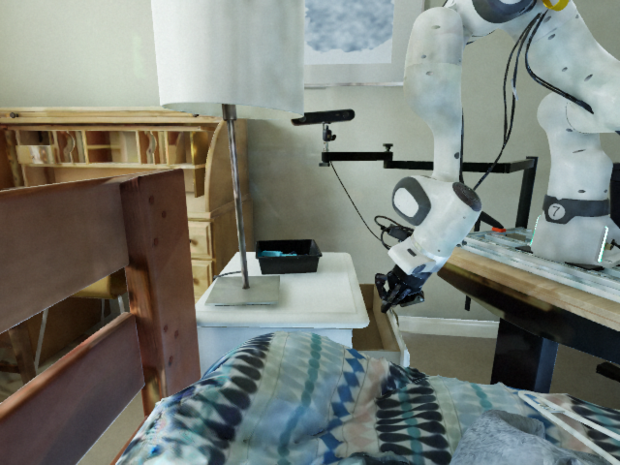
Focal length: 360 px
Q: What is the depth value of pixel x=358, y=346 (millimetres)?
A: 911 mm.
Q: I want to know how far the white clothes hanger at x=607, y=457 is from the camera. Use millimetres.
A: 380 mm.
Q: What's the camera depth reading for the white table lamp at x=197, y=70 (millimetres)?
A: 547 mm.
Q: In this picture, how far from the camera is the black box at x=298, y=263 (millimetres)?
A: 908 mm.
